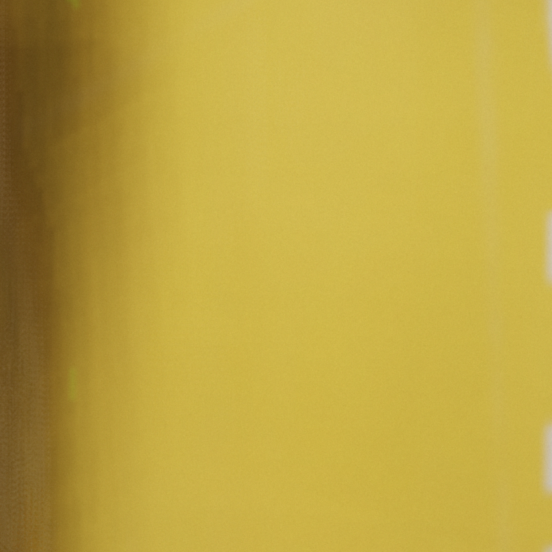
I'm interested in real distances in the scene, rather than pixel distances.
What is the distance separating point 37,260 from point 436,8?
2.4 centimetres

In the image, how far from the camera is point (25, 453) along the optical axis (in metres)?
0.061

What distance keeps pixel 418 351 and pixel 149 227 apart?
1.5 cm

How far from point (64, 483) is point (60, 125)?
19mm

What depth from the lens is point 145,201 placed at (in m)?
0.058

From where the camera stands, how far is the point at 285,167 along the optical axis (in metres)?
0.057

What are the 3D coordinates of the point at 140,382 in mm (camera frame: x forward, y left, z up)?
(60, 7, -5)

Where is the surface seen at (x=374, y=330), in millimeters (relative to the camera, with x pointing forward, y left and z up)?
(58, -5, -3)

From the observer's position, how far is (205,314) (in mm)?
58

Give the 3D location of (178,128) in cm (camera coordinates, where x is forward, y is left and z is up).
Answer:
(5.7, 0.5, 0.7)

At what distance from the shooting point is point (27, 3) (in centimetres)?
5.8

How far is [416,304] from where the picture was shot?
0.188 ft

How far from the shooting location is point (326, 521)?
59mm

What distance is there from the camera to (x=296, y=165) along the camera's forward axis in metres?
0.057

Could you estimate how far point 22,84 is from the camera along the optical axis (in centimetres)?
5.8
